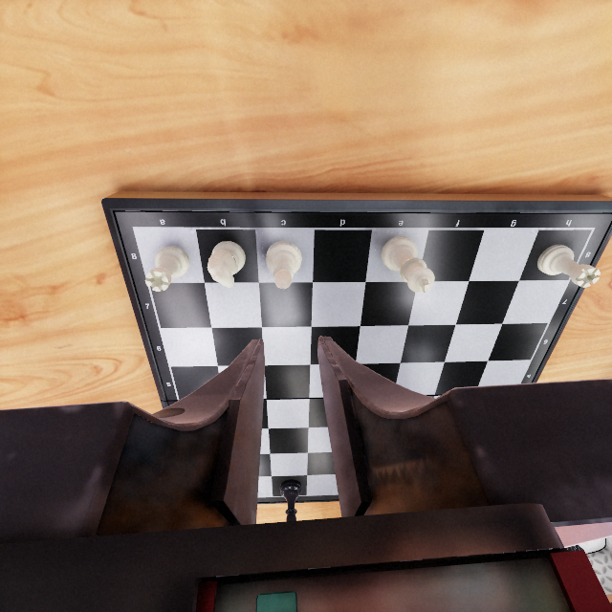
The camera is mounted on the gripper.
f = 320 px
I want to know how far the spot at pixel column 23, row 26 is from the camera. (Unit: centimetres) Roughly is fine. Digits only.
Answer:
14
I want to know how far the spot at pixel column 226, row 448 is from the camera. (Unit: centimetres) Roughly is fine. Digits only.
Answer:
7
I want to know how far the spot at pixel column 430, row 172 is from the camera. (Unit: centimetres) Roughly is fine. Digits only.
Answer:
18
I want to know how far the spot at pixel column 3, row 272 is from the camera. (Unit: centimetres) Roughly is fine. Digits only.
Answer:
20
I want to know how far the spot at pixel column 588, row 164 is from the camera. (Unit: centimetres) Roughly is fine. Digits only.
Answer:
18
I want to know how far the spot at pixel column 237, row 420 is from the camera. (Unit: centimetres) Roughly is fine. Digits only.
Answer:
8
